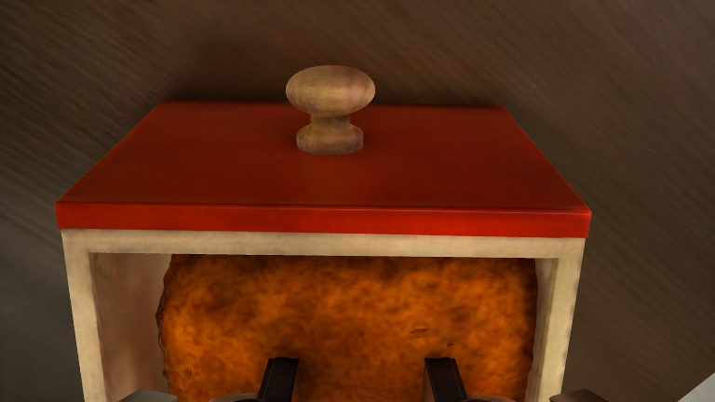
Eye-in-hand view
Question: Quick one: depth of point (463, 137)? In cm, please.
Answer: 19.3

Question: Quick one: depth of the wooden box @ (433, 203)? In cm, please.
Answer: 14.7

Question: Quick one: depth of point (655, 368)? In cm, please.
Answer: 27.8

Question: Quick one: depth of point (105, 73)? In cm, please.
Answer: 22.3

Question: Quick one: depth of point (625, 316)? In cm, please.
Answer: 26.7

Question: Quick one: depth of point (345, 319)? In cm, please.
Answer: 15.7

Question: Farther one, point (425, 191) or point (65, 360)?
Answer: point (65, 360)

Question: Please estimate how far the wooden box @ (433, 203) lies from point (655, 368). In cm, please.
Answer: 18.2

